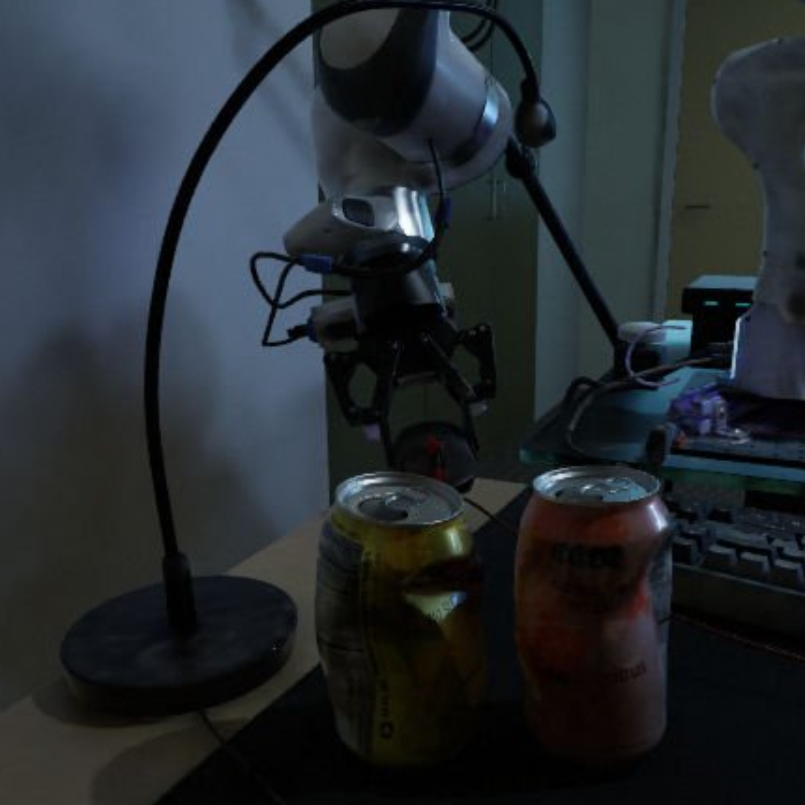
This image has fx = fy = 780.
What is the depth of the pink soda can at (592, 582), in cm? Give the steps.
Actual span ≈ 13.0 cm
Edge pixels: (586, 767), (597, 466)
Apparent span = √((597 − 586)² + (767 − 466)²) = 301 px
Depth = focal length × actual span / apparent span = 780 × 13.0 / 301 = 33.7 cm
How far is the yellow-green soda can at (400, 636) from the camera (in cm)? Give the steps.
Actual span ≈ 12.8 cm
Edge pixels: (397, 471), (403, 773)
Apparent span = √((403 − 397)² + (773 − 471)²) = 302 px
Depth = focal length × actual span / apparent span = 780 × 12.8 / 302 = 33.1 cm
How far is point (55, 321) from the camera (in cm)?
76.4
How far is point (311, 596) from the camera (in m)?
0.503
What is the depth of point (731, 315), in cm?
131.2
